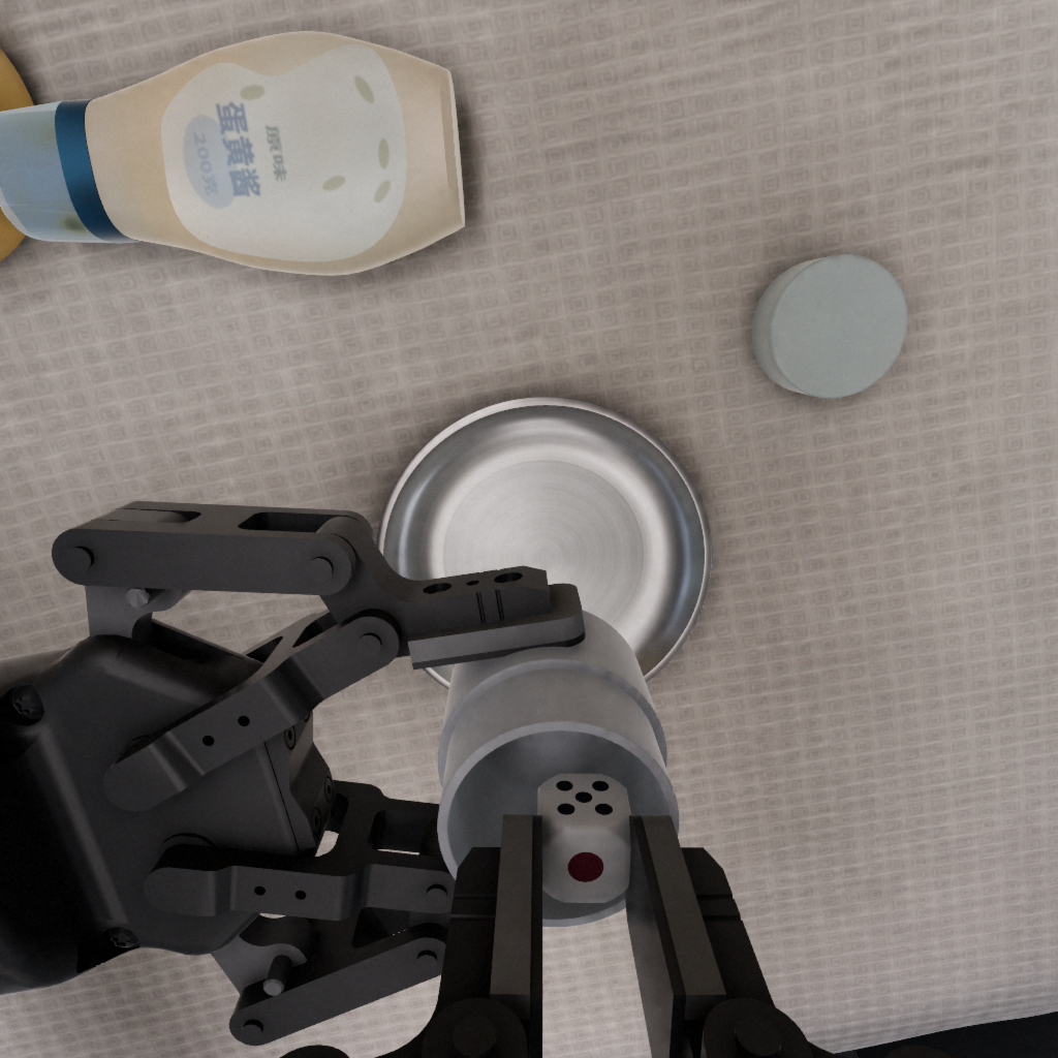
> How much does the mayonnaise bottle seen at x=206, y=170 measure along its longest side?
12.5 cm
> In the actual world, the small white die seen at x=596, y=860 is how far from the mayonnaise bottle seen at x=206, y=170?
22.8 cm
